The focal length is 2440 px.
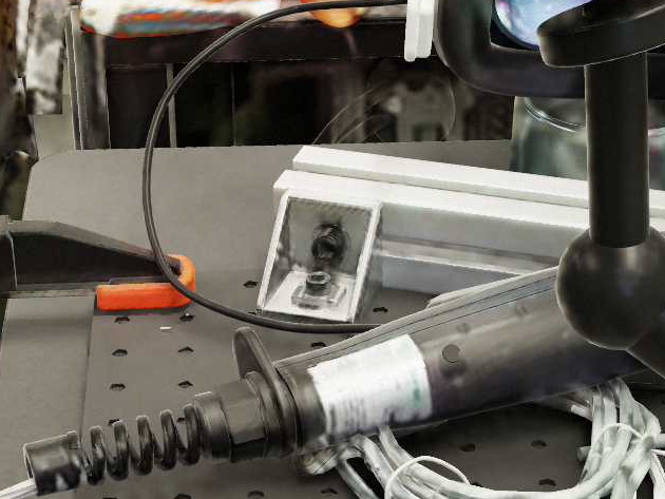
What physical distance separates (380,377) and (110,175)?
294mm

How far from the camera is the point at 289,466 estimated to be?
859 mm

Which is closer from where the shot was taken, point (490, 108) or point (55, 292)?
point (55, 292)

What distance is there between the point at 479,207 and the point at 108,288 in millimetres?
148

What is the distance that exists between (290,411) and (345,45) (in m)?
1.12

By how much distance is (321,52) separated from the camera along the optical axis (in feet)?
6.33

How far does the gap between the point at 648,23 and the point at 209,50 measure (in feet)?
2.10

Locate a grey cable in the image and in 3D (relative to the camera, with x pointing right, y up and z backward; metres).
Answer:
[624,433], at (0.098, -0.062, -0.824)

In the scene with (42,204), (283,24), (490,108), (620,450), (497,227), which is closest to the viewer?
(620,450)

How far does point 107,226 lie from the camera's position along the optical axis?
1.05 m

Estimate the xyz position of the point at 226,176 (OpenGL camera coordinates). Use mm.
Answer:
(-47, 32, -1089)

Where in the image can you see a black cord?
[158, 257]

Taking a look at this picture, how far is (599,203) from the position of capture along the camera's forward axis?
0.40 m

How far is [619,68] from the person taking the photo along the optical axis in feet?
1.26

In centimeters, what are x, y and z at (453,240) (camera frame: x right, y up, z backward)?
(4.7, 0.4, -95.0)

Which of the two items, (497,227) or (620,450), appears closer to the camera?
(620,450)

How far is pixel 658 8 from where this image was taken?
1.223 feet

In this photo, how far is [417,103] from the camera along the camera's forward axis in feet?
6.65

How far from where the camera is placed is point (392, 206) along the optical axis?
952mm
